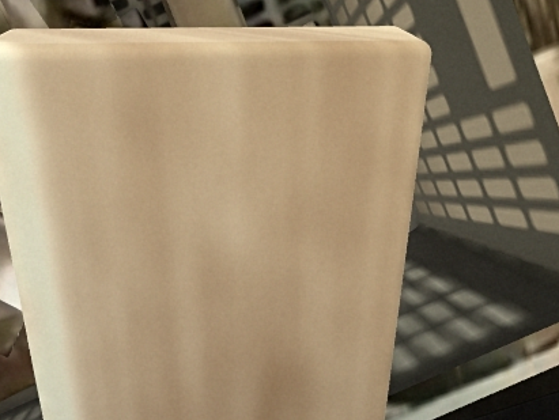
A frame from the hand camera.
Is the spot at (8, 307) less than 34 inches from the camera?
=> Yes
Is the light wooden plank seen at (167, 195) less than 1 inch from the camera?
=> No
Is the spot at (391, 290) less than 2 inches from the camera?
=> No
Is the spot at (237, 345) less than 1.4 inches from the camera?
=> No
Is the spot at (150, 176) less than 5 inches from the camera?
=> Yes
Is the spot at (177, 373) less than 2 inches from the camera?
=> No
